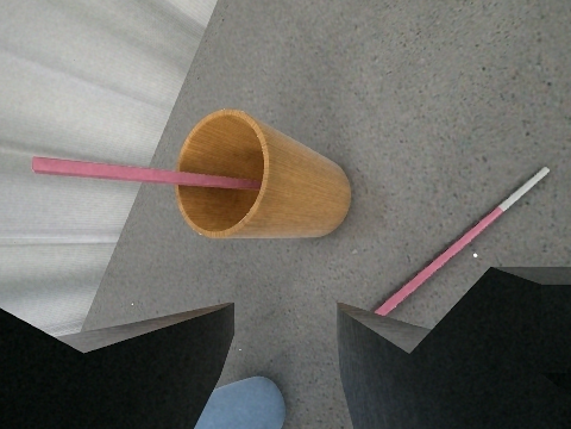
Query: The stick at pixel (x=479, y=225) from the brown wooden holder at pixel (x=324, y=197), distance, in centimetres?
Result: 11.9
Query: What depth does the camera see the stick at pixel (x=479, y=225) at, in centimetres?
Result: 21.7
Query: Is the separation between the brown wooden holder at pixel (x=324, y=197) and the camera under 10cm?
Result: nope
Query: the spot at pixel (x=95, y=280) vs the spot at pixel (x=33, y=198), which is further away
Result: spot at pixel (x=95, y=280)
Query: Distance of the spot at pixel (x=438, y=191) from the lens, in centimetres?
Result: 24.1
